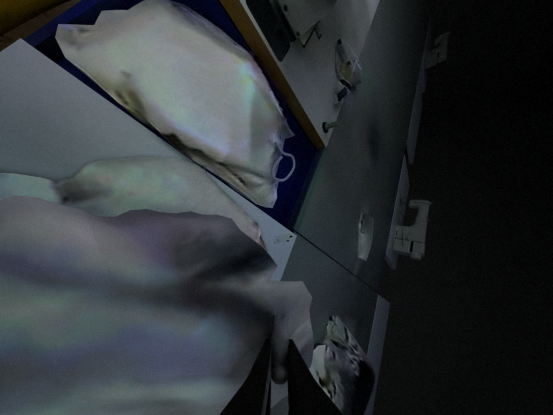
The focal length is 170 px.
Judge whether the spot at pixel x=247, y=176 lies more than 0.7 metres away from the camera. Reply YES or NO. NO
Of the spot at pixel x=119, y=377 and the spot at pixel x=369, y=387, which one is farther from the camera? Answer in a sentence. The spot at pixel x=369, y=387 sits farther back.
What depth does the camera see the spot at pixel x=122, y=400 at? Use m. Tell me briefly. Looks like 0.119 metres.
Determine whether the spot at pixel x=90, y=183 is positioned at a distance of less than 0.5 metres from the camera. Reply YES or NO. YES
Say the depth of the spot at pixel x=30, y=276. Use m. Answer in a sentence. Its depth is about 0.098 metres.
